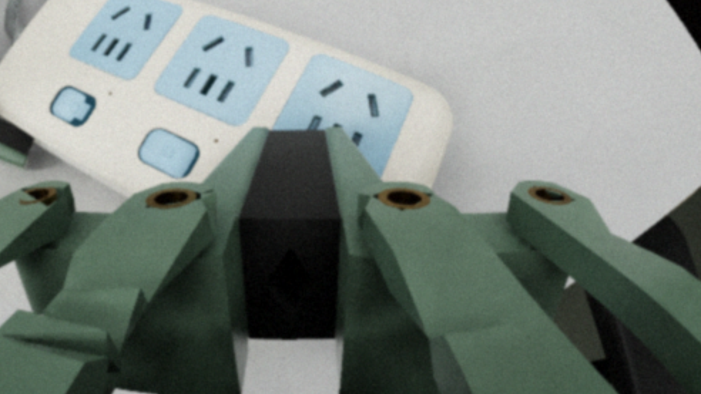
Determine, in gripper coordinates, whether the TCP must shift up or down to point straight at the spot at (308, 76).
up
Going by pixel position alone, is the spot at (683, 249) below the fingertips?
yes
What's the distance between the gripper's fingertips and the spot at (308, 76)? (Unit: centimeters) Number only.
3.7
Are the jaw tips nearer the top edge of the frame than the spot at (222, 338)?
yes
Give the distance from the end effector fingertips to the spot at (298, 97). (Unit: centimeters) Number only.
3.0
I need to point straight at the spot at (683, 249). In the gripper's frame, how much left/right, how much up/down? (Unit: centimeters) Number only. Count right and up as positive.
(26.8, -8.4)
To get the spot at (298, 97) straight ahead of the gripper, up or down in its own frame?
up
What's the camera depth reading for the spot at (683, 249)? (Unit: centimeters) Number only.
20.3
